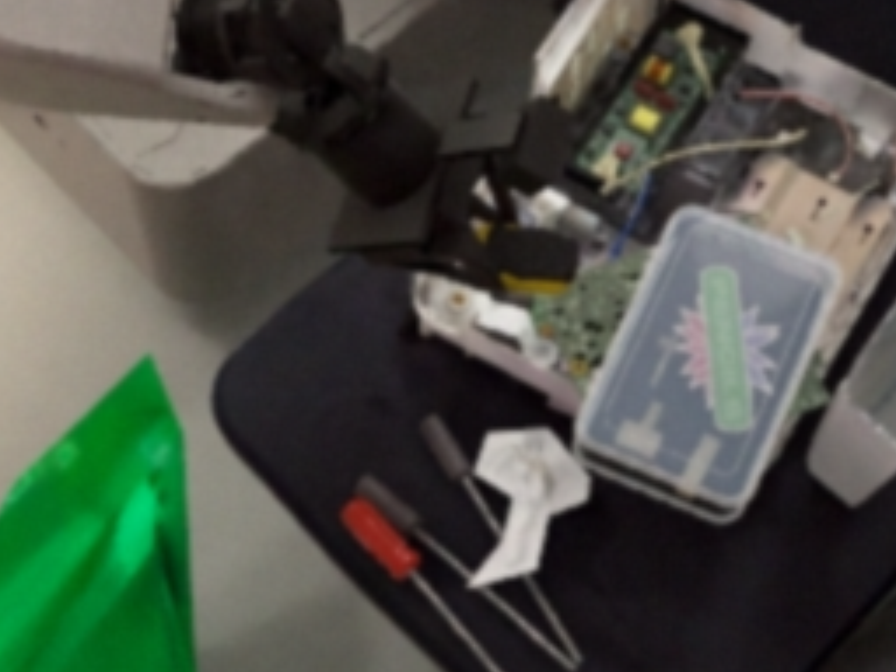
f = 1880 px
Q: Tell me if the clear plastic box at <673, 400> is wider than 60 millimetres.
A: yes
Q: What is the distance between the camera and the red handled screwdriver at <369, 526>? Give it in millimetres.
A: 1169 millimetres
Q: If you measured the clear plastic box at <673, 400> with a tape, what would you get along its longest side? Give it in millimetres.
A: 173 millimetres
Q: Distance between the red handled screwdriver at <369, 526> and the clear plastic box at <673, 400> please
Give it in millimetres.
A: 212 millimetres
